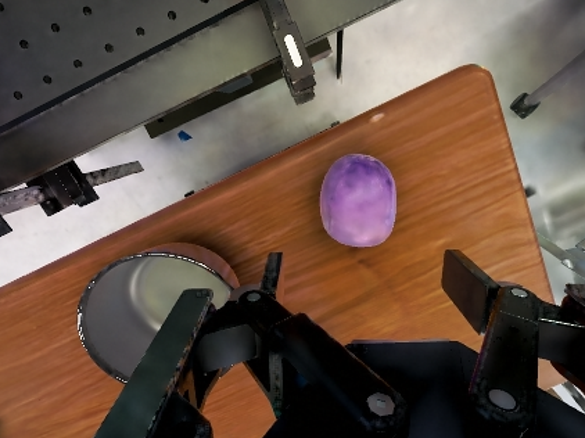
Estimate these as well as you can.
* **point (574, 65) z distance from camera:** 31 inches
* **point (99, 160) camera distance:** 39 inches
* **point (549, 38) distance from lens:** 34 inches
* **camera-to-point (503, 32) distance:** 34 inches
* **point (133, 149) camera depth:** 39 inches
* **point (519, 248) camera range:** 11 inches
